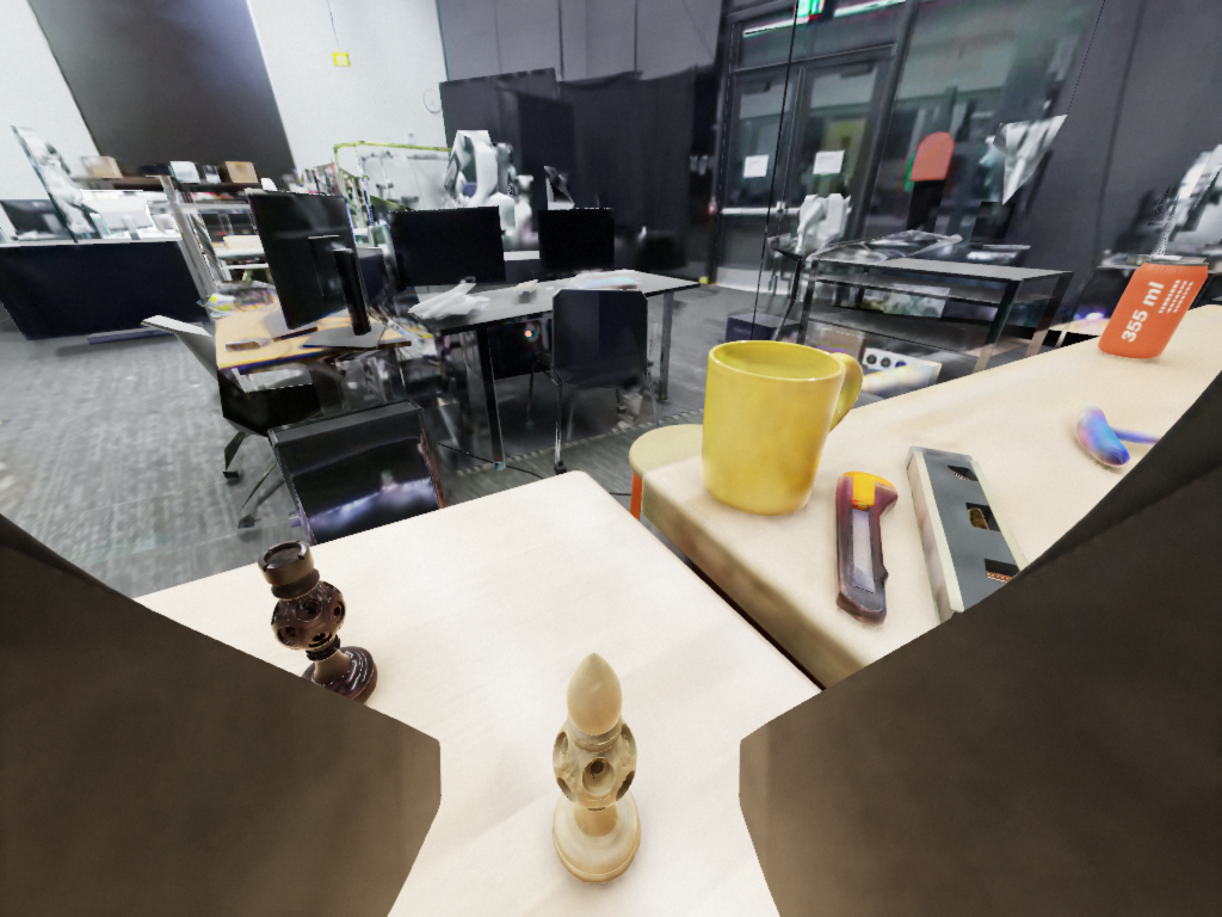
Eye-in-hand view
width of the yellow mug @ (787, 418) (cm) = 8.1
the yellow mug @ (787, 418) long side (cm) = 12.7
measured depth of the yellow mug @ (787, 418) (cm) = 27.6
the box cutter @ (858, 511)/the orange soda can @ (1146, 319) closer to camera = box cutter
